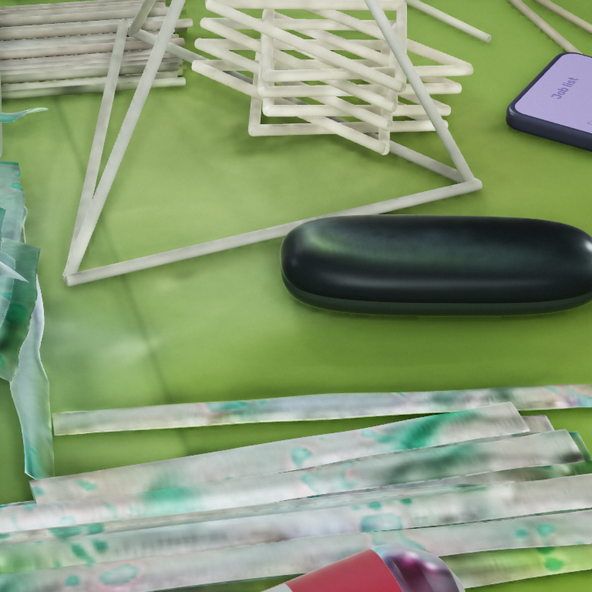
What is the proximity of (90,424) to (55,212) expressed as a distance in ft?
0.495

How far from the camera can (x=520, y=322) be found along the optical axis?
33.20 inches

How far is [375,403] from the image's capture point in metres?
0.787

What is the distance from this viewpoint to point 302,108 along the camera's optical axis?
3.003ft

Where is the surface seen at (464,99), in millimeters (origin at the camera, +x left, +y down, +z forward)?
(-79, -92, 992)

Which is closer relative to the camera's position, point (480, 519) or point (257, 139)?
point (480, 519)

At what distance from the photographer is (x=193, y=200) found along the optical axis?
906 mm

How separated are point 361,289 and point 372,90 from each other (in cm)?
14.1

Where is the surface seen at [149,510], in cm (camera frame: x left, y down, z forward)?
(5.0, 7.3, 72.3)

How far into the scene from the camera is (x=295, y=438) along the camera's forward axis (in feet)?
2.494

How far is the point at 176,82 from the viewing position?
98.6cm

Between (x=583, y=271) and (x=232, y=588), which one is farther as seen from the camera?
(x=583, y=271)

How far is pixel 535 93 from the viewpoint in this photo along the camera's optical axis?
98.1 centimetres

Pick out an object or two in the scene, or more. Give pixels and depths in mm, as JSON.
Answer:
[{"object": "stick pyramid", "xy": [88, 225], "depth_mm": 844}, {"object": "black glasses case", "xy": [426, 286], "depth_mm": 822}, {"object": "skewer star", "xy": [330, 69], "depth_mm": 915}]

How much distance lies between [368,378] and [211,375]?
0.060 m

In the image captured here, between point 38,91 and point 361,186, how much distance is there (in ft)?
0.526

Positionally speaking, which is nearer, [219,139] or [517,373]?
[517,373]

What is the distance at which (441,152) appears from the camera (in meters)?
0.951
